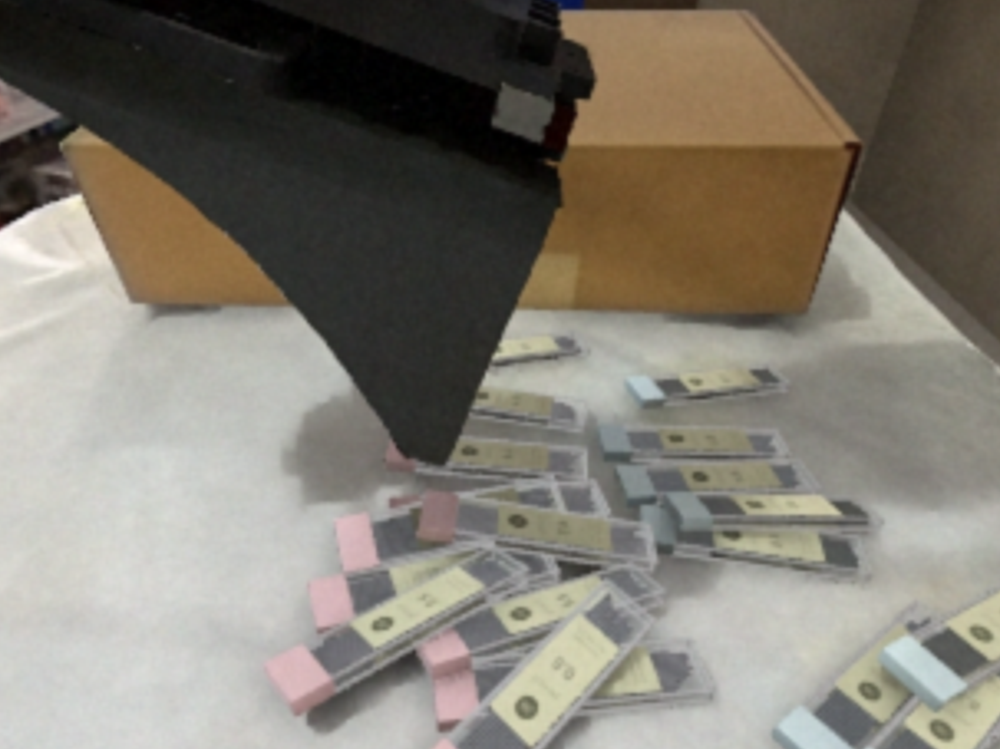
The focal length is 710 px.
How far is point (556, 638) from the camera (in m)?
0.187
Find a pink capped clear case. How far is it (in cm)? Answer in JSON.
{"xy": [341, 645], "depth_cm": 18.3}
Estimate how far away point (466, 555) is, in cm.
22.1
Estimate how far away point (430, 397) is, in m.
0.168
